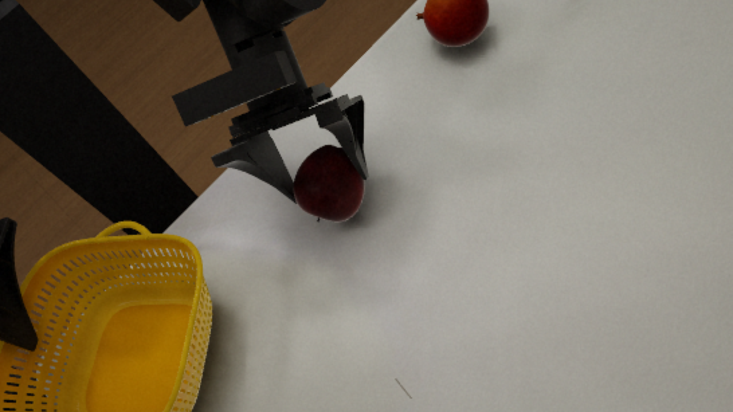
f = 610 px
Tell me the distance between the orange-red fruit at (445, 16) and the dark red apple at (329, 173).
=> 22.2 cm
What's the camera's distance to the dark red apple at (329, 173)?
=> 57.8 cm
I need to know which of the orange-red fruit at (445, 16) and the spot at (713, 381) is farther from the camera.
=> the orange-red fruit at (445, 16)
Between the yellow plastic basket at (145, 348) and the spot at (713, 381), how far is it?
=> 50.4 cm
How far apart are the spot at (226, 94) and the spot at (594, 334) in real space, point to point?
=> 35.3 cm
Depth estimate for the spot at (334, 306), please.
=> 58.0 cm
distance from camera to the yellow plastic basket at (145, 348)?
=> 60.6 cm
